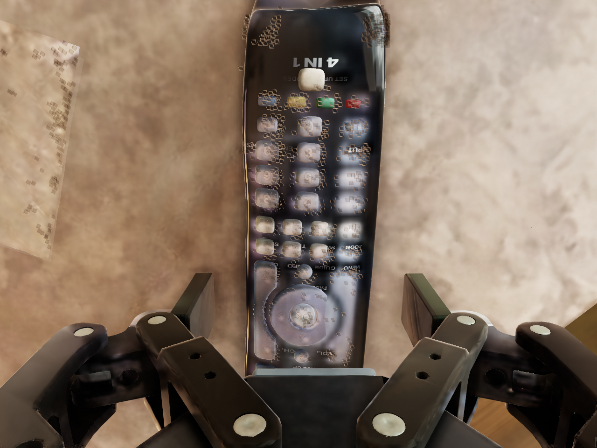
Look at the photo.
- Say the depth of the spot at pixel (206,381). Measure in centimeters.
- That's 9.4 centimeters.
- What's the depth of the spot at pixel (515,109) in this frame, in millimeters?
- The spot at pixel (515,109) sits about 171 millimeters away.
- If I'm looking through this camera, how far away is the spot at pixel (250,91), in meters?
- Approximately 0.143 meters.
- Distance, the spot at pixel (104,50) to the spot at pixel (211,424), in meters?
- Just about 0.141 meters.
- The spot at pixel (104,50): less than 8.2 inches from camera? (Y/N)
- Y.
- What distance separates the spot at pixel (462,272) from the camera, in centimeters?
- Its depth is about 18.8 centimeters.
